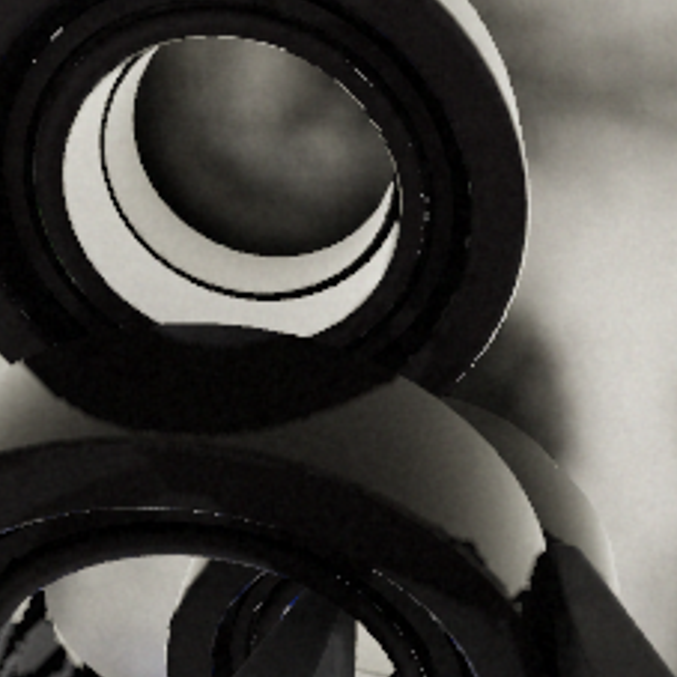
Check whether the distance from the camera to the surface at (x=633, y=269) is below 32 centimeters. (yes/no) Answer: Yes.
Camera-to-surface at (x=484, y=159) range in cm? Reply in plain English. Answer: The depth is 11.0 centimeters.
Figure out whether the surface at (x=87, y=64) or the surface at (x=490, y=7) is nearer the camera. Reply in plain English. Answer: The surface at (x=87, y=64), by the look of it.
Range to the surface at (x=404, y=329) in cm? Reply in plain English. Answer: I'd estimate 12.8 centimeters.
Which has more distance from the camera: the surface at (x=272, y=347) or the surface at (x=427, y=174)? Reply in plain English. Answer: The surface at (x=427, y=174) is farther.
Estimate the distance that separates the surface at (x=484, y=159) and the surface at (x=87, y=64). Measure in cm. Reply in plain English. Answer: Best guess: 4.6 centimeters.
How far apart are the surface at (x=490, y=7) and the surface at (x=404, y=329) in real space, point to point in cm? Reply in plain English. Answer: It comes to 5.3 centimeters.
